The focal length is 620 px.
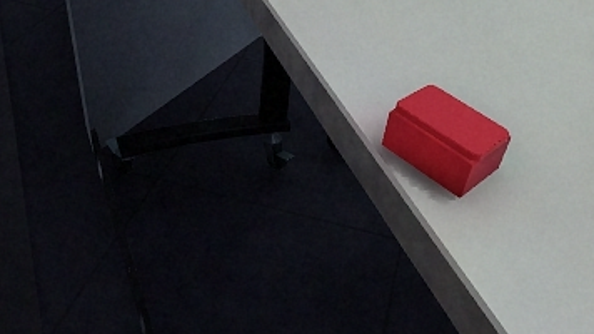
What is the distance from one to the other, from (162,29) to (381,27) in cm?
118.6

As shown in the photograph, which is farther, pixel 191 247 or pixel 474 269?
pixel 191 247

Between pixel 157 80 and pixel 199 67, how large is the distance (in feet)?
0.503

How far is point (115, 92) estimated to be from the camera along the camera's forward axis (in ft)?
4.307

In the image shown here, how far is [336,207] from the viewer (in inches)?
50.16

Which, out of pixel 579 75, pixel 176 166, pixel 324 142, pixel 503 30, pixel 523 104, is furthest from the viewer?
pixel 324 142

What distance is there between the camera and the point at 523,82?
0.227 metres

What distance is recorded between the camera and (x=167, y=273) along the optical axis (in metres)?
1.114

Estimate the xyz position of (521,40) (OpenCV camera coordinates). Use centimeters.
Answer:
(9.4, -5.3, 25.2)

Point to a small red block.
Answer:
(466,141)

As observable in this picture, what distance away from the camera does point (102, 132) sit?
4.344ft

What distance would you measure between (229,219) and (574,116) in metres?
1.041

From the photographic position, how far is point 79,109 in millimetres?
1432

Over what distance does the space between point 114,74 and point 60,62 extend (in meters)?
0.339

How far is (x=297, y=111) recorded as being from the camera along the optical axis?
4.963ft

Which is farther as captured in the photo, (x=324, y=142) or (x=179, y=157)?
(x=324, y=142)

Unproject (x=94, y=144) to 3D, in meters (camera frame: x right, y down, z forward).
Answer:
(-0.385, -0.042, 1.263)

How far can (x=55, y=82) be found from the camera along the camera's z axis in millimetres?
1497
